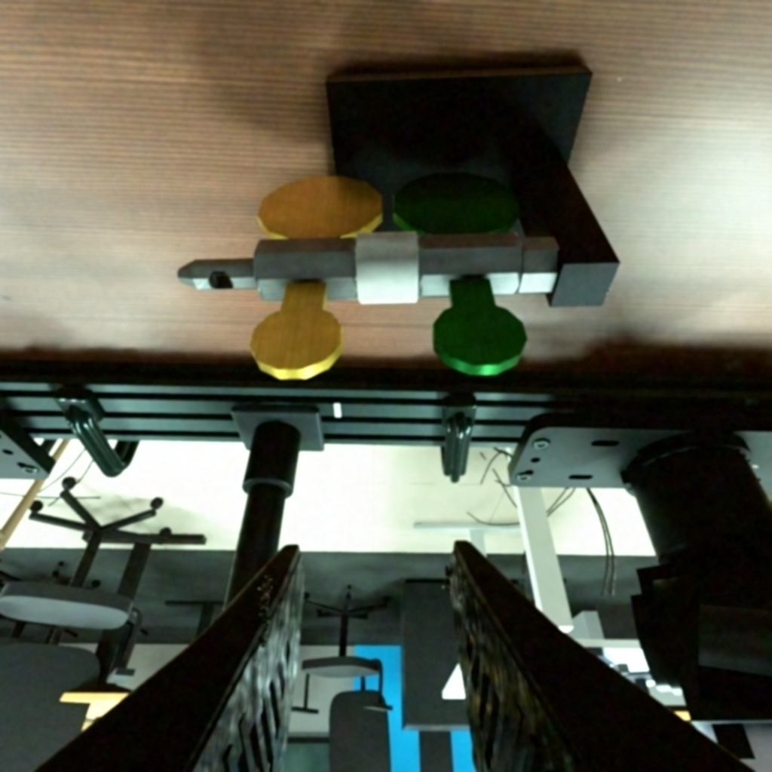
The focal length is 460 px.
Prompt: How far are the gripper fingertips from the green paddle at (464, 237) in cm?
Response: approximately 9.4 cm

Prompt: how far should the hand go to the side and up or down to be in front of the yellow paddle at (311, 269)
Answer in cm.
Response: left by 1.8 cm and up by 5.1 cm

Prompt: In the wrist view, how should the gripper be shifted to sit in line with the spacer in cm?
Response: right by 0.5 cm and up by 5.6 cm

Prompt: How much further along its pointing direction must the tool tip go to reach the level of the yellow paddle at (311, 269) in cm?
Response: approximately 6.3 cm

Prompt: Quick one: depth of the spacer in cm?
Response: approximately 13.1 cm

